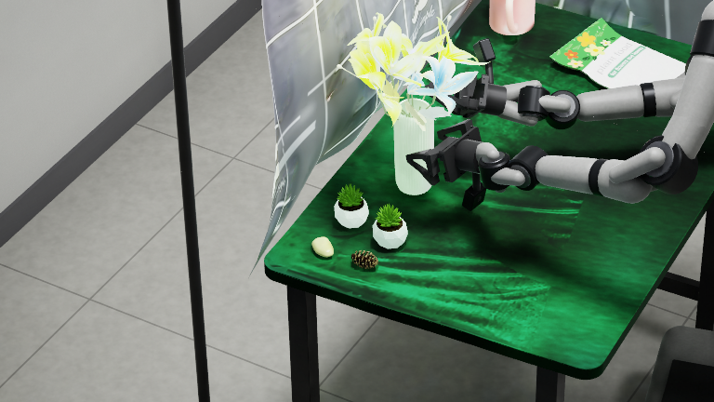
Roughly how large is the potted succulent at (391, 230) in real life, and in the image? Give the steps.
Physical size ≈ 7.0 cm
Edge pixels: (378, 213), (401, 244)
Apparent size = √((401 - 378)² + (244 - 213)²) = 39 px
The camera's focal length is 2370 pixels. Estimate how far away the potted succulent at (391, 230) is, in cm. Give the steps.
Distance = focal length × physical size / apparent size = 2370 × 7.0 / 39 = 425.4 cm
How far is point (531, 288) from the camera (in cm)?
422.2
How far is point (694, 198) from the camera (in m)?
4.414
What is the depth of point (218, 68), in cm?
605.4
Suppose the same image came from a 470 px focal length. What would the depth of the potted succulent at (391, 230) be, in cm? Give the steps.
Distance = focal length × physical size / apparent size = 470 × 7.0 / 39 = 84.4 cm
